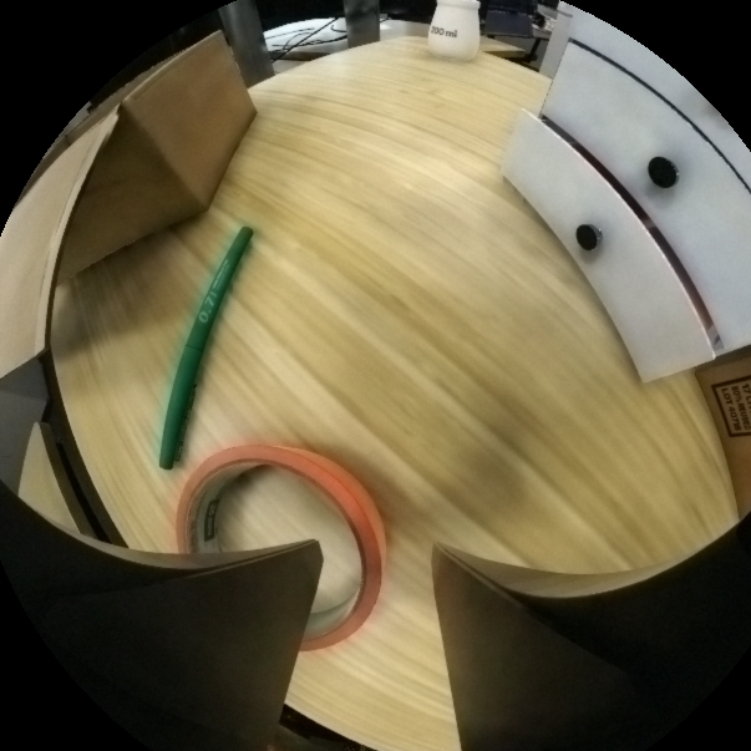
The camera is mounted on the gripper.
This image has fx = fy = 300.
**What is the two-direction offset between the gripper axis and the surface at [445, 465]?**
Right by 2.8 cm, up by 1.2 cm

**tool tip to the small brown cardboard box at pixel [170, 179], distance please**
23.1 cm

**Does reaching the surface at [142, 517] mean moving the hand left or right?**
Left

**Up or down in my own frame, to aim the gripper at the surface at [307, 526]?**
Down

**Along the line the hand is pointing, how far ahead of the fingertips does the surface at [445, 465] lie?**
3.8 cm

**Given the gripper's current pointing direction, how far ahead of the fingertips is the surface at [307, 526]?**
2.3 cm

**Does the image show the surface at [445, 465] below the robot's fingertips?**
No

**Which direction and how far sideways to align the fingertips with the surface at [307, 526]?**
Left by 3.3 cm

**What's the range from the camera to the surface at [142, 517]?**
11.7 cm

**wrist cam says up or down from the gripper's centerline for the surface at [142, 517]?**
Down

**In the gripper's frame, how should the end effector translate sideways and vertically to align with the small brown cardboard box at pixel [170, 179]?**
Left by 13.4 cm, up by 17.0 cm

